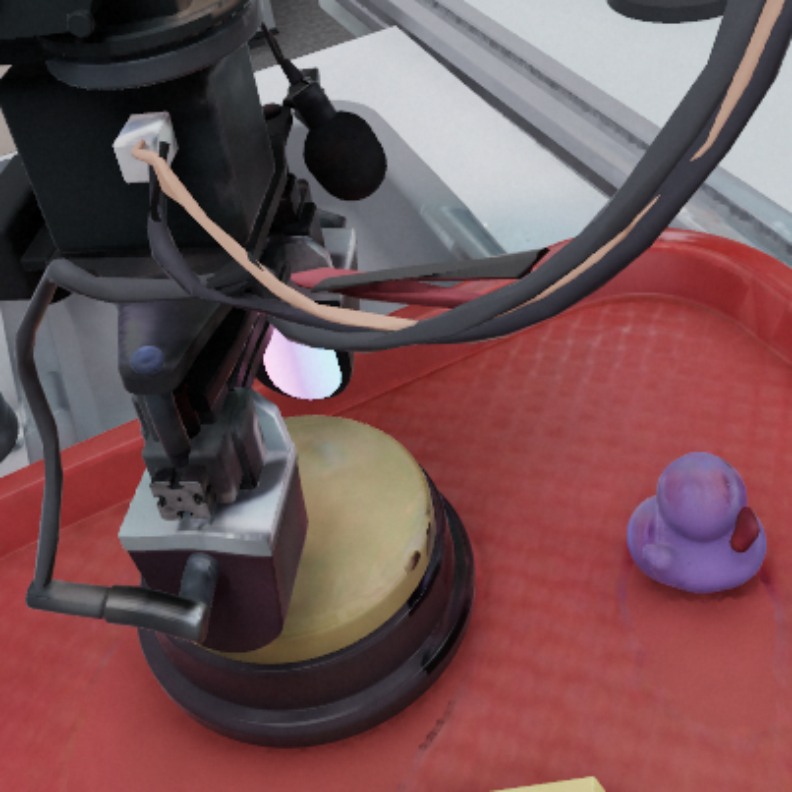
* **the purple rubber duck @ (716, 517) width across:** 3 cm
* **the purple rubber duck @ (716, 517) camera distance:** 25 cm
